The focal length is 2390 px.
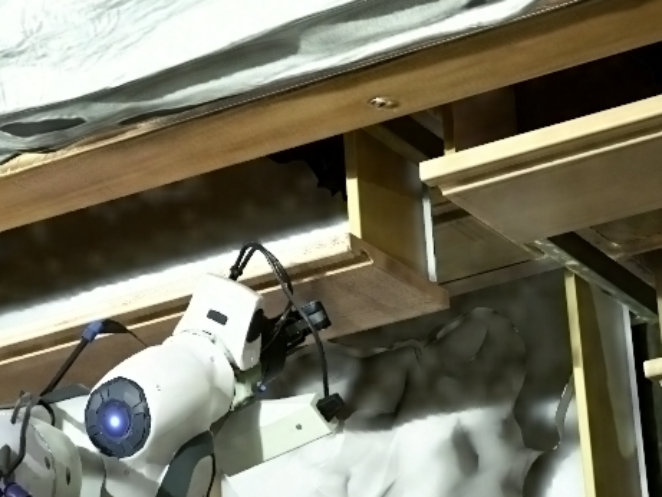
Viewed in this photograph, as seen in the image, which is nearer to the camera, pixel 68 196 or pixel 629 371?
pixel 68 196

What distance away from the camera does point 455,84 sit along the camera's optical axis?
209.2cm

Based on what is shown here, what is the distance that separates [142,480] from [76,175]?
0.308 m

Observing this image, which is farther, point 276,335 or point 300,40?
point 276,335

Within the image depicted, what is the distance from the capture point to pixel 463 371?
114.47 inches

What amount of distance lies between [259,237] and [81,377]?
0.242 meters

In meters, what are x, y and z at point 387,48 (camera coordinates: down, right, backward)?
(-0.168, 0.047, -2.012)

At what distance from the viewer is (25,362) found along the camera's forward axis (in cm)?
249.9

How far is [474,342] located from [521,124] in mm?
561

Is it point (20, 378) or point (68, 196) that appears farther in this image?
point (20, 378)

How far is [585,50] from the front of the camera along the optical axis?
2043 millimetres

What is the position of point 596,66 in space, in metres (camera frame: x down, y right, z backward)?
(-0.181, 0.265, -2.384)

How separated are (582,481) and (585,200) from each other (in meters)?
0.629

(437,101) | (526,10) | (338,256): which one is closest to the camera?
(526,10)

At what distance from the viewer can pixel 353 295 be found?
2372 millimetres

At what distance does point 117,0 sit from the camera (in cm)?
196.9

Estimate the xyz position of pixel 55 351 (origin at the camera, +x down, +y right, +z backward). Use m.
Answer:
(0.106, -0.285, -2.472)

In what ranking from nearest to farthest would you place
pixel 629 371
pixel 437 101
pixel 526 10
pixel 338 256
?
pixel 526 10 < pixel 437 101 < pixel 338 256 < pixel 629 371

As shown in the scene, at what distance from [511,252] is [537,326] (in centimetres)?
28.6

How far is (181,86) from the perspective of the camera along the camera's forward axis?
2.084 metres

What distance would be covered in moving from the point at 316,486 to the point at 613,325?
0.415 meters

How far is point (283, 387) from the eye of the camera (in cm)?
302.9

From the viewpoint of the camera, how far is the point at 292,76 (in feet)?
6.756
